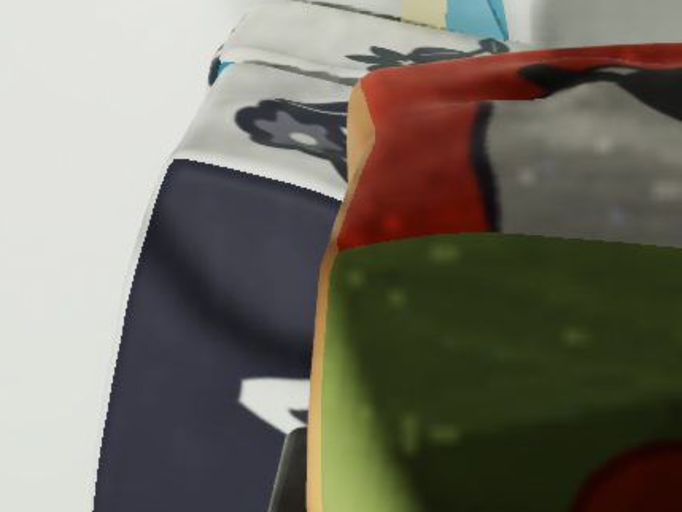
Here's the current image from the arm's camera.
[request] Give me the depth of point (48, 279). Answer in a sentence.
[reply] Point (48, 279) is at a depth of 17.1 inches.
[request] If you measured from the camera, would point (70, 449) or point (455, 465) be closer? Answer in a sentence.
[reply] Of point (70, 449) and point (455, 465), the camera is closer to point (455, 465).
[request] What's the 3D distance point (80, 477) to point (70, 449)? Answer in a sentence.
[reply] Point (70, 449) lies at a distance from point (80, 477) of about 0.4 inches.
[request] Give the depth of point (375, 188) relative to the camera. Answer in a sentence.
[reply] From the viewpoint of this photo, point (375, 188) is 5.3 inches away.
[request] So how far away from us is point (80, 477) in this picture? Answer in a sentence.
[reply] Seen from the camera, point (80, 477) lies at a depth of 17.9 inches.
